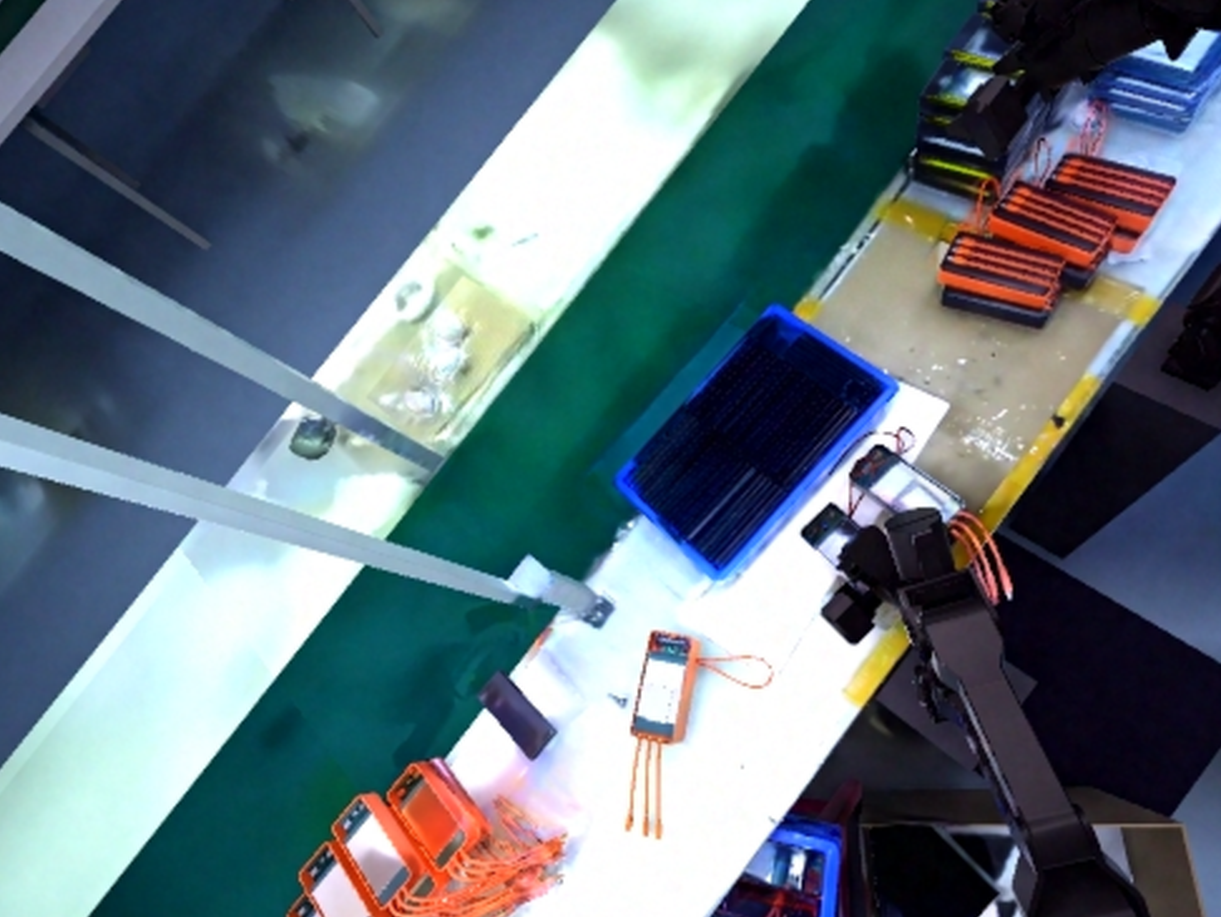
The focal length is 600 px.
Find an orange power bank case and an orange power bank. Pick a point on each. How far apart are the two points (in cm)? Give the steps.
Orange power bank case: at (692, 649), depth ≈ 83.9 cm
Orange power bank: at (342, 880), depth ≈ 85.3 cm
Gap in the image plane ≈ 59.8 cm
Depth gap = 85.3 - 83.9 = 1.4 cm
Total distance = √(gap in the image plane² + depth gap²) = √(59.8² + 1.4²) = 59.8 cm
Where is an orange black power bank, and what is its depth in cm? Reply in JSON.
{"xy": [976, 272], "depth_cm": 83.6}
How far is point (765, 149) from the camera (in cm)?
109.4
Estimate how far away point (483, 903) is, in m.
0.818
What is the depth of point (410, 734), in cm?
99.0
